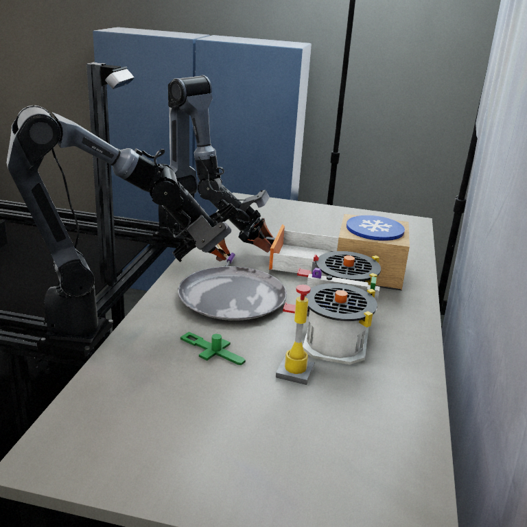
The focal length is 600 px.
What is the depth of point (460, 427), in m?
1.34
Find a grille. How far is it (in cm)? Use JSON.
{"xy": [340, 300], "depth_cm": 121.6}
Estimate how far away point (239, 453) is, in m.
0.97
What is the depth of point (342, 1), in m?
2.48
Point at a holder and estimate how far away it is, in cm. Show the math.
Position in the image: (289, 369)
Edges: (281, 362), (312, 369)
Size in the image = √((312 − 281)² + (369 − 362)²) = 32 px
Actual size ≈ 6.4 cm
Depth = focal length × actual size / size in the image = 600 × 6.4 / 32 = 120.0 cm
